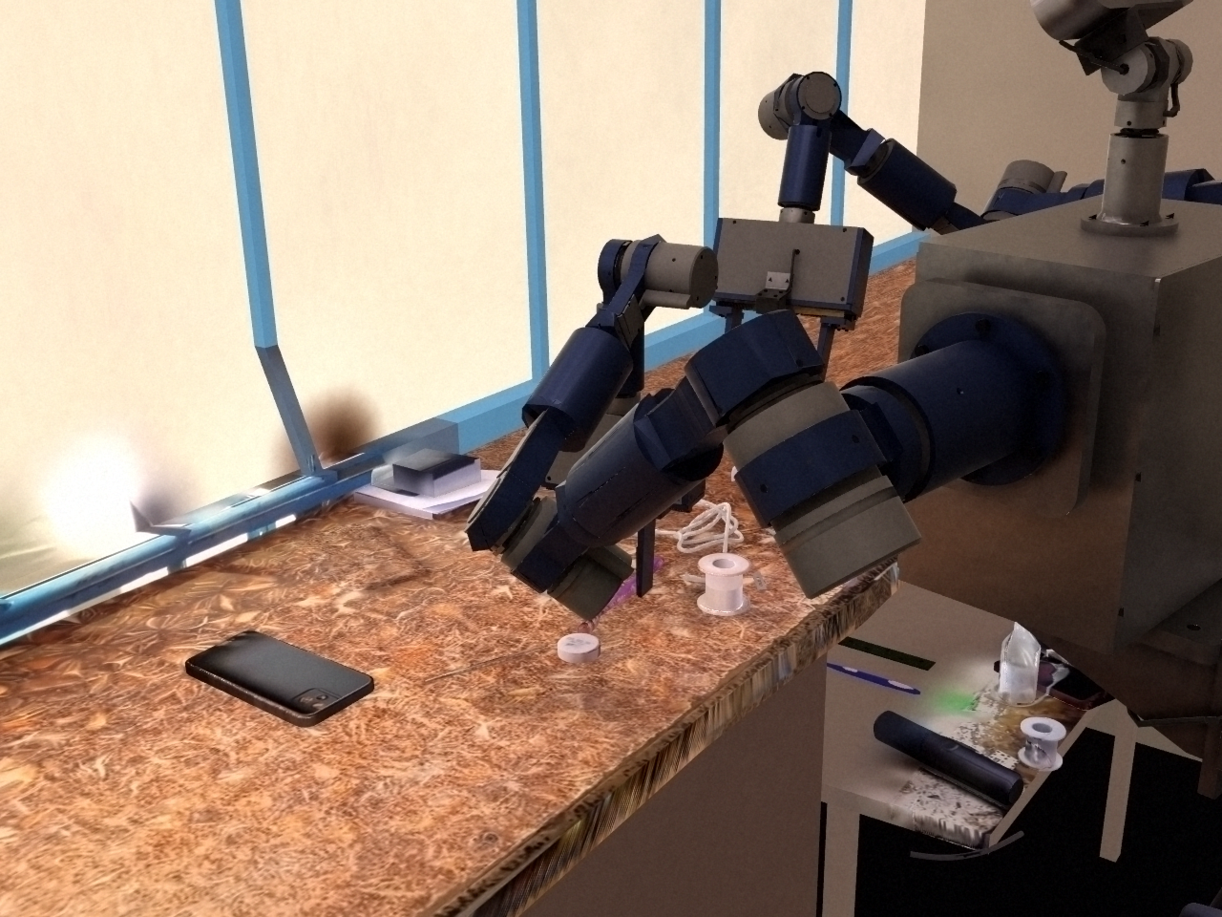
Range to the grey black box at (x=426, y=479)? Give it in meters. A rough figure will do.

1.6

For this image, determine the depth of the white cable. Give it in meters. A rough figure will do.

1.4

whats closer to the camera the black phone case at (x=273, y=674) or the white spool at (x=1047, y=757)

black phone case

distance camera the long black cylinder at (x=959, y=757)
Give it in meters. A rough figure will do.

1.5

